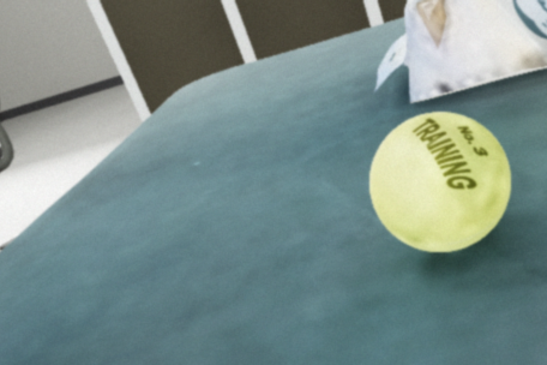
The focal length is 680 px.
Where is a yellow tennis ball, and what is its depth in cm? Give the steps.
Position in the image: (448, 201)
Opposite edges: (391, 231), (490, 132)
Size in the image = sqrt((490 - 391)^2 + (231 - 132)^2) = 140 px
Real size: about 6.4 cm
Distance = focal length * real size / size in the image = 680 * 6.4 / 140 = 31.1 cm
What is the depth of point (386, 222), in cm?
31.5
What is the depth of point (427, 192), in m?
0.293
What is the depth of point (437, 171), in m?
0.292
